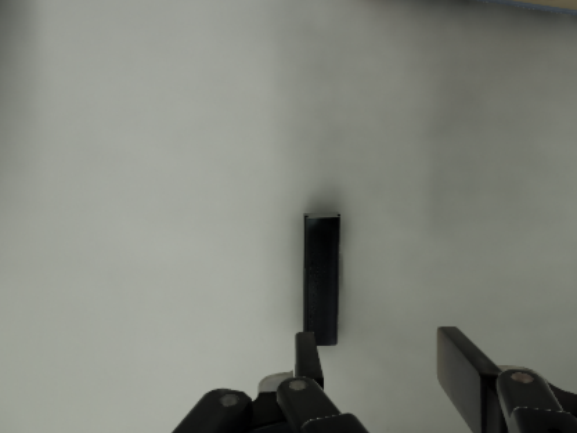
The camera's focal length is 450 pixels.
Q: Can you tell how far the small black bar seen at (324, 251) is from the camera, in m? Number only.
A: 0.222
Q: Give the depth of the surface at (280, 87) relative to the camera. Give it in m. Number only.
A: 0.227
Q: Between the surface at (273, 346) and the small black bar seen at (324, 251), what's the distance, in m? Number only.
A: 0.067
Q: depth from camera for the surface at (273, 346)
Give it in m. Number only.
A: 0.249
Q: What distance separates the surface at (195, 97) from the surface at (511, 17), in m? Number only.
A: 0.160
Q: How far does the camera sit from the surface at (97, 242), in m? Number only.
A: 0.236
